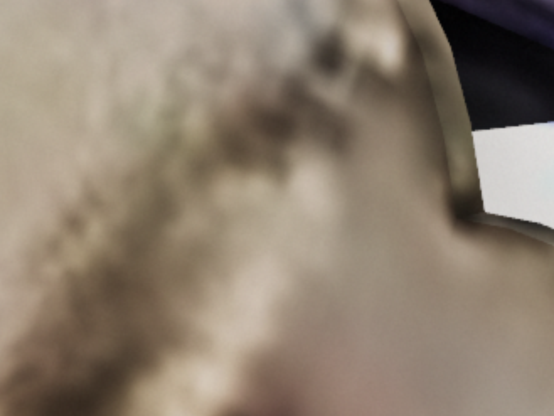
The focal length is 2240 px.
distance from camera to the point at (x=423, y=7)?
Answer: It's 212 mm away.
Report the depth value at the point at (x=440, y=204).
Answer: 212 mm.
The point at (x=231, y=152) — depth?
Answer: Approximately 229 mm.
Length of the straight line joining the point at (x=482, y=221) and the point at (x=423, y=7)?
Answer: Somewhere around 21 mm.
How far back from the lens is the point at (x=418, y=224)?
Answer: About 217 mm.
